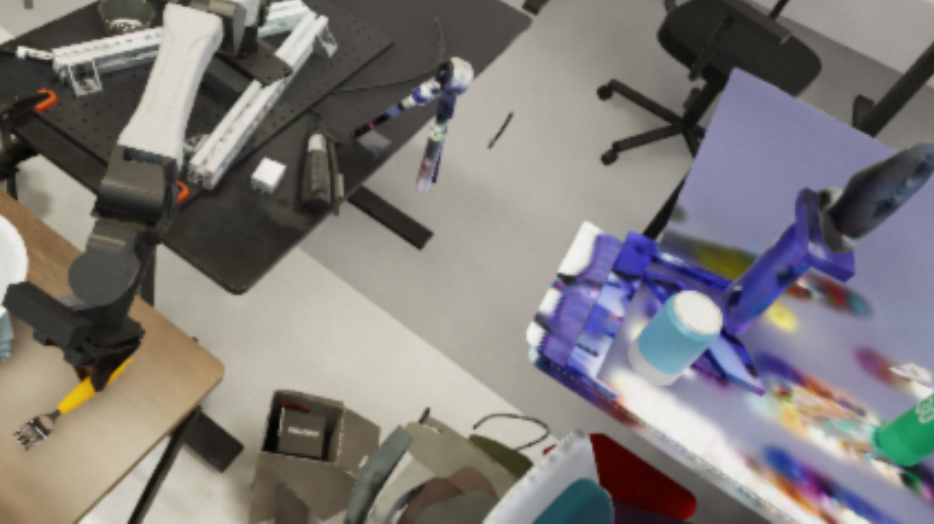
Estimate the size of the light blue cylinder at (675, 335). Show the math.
Physical size ≈ 14.3 cm
Edges: (637, 374), (711, 300)
Size in the image = √((711 - 637)² + (374 - 300)²) = 105 px
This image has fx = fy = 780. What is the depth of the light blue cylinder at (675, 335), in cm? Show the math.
Depth = focal length · physical size / size in the image = 780 · 14.3 / 105 = 106.2 cm
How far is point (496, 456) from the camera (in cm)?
140.9
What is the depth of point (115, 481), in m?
0.878
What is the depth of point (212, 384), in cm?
98.7
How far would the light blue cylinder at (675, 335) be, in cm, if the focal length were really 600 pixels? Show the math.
Depth = focal length · physical size / size in the image = 600 · 14.3 / 105 = 81.7 cm
